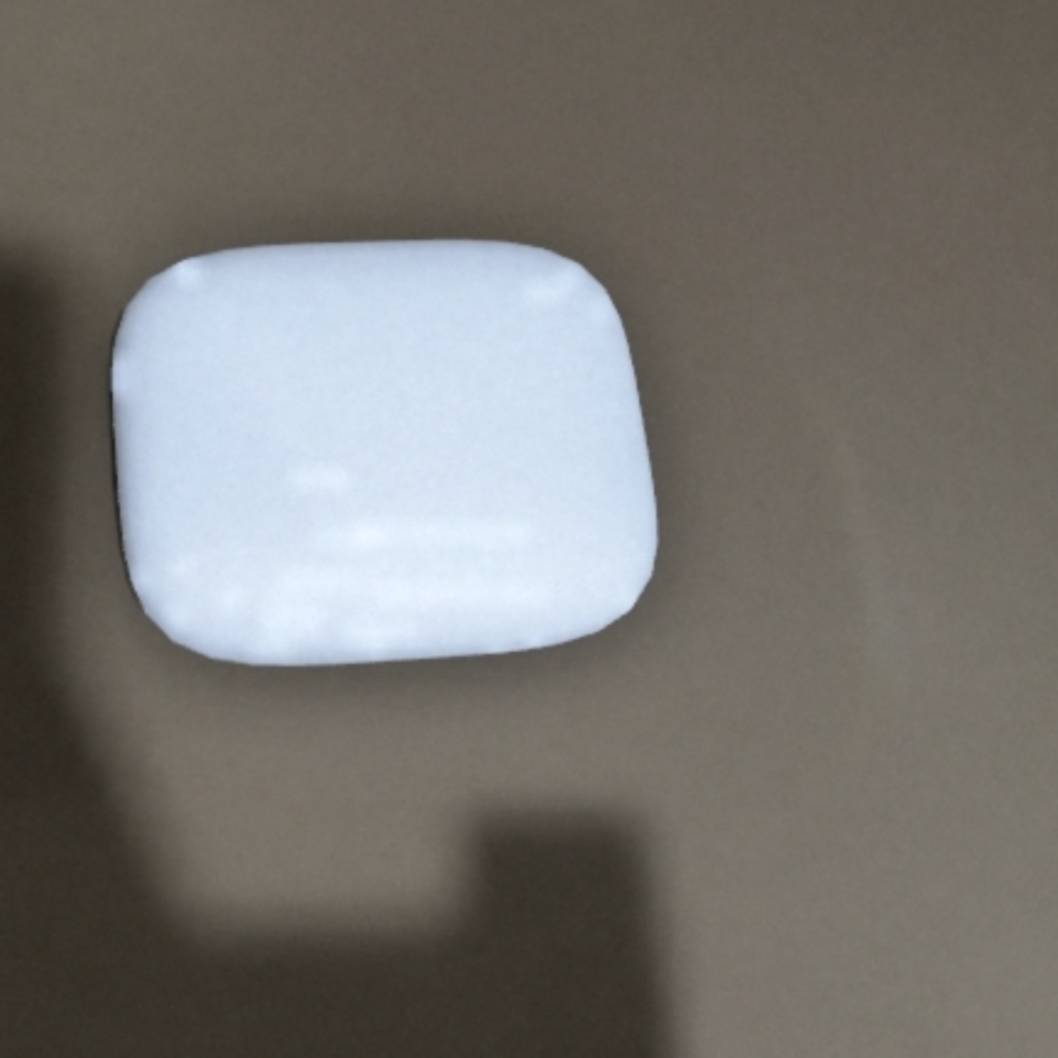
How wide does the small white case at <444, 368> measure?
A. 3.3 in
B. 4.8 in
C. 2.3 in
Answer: C.
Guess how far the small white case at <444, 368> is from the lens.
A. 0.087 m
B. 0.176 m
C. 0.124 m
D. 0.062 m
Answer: B.
